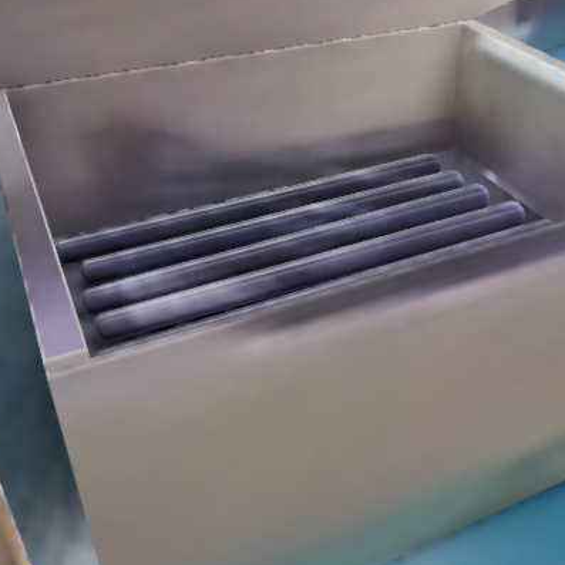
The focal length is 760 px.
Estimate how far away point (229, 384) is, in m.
0.12
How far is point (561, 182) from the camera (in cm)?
21.9
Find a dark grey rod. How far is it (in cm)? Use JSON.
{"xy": [343, 265], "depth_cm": 19.8}
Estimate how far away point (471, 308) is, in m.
0.14
